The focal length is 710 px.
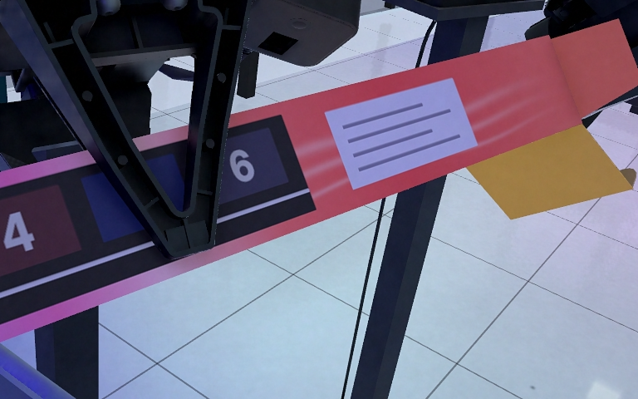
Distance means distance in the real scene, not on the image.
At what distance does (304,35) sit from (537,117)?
100 mm

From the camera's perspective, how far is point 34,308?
0.573 feet

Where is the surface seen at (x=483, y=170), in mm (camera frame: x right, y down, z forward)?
(83, -14, 355)

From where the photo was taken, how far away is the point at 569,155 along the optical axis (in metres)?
0.32

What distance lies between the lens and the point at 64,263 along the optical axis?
0.18 metres

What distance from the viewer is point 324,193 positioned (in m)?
0.23

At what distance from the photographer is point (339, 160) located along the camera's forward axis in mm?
231

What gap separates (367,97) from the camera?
9.54 inches

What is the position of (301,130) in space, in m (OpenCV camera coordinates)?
(-0.005, -0.022, 0.226)

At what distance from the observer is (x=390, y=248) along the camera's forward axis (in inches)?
39.17

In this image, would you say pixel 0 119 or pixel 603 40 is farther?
pixel 603 40

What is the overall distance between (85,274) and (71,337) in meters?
0.48

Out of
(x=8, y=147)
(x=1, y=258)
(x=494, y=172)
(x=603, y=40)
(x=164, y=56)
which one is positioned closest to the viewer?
(x=1, y=258)

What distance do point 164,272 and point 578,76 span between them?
19.6cm

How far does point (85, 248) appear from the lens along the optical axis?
0.18 m

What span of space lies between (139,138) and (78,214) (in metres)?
0.03

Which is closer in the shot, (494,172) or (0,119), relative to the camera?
(0,119)

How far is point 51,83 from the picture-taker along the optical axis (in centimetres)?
18.0

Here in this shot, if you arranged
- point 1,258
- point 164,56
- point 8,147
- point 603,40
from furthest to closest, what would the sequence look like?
1. point 603,40
2. point 8,147
3. point 164,56
4. point 1,258

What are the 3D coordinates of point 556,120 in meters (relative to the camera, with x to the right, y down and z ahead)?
(0.097, -0.033, 0.290)

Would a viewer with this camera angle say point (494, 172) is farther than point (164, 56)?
Yes

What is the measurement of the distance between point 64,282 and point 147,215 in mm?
27

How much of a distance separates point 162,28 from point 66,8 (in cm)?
2.7
